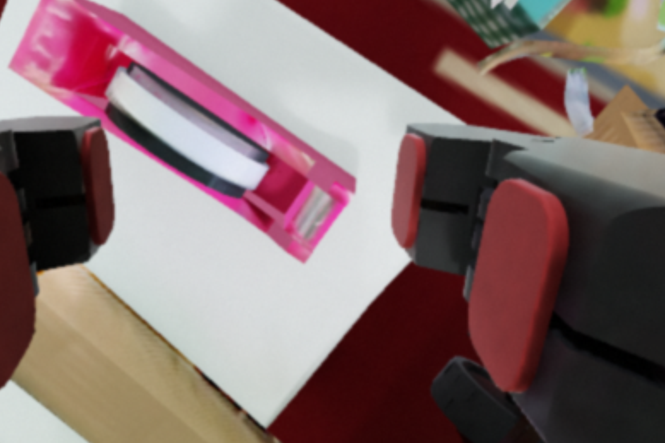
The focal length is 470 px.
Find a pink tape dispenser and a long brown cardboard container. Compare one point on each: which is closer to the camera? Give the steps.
Pink tape dispenser: pixel (238, 146), depth ≈ 21.2 cm
Long brown cardboard container: pixel (123, 401), depth ≈ 30.4 cm
Compare the depths: 21.2 < 30.4
Answer: pink tape dispenser
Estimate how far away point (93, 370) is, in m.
0.298
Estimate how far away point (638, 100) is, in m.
0.481
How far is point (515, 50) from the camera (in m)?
0.457
